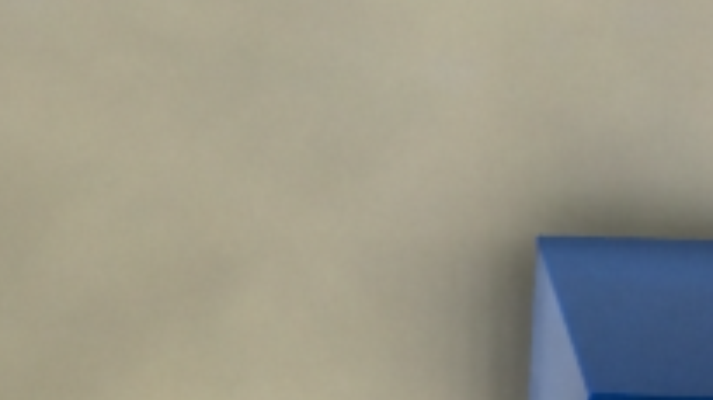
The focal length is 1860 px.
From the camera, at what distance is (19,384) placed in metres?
0.234

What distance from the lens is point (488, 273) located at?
23.0 cm

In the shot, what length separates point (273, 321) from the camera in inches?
9.12

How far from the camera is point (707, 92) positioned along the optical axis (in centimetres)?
22.4

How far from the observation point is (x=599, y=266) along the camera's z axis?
0.214 meters

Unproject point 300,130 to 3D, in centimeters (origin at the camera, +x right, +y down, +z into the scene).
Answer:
(-0.7, -0.8, 22.6)

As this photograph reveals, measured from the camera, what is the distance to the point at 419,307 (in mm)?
231

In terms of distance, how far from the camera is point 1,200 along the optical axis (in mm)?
229

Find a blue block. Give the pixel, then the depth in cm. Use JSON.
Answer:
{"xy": [673, 380], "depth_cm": 17.5}

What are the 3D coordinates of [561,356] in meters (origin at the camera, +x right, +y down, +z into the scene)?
(0.021, 0.016, 0.195)

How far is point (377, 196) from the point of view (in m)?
0.228
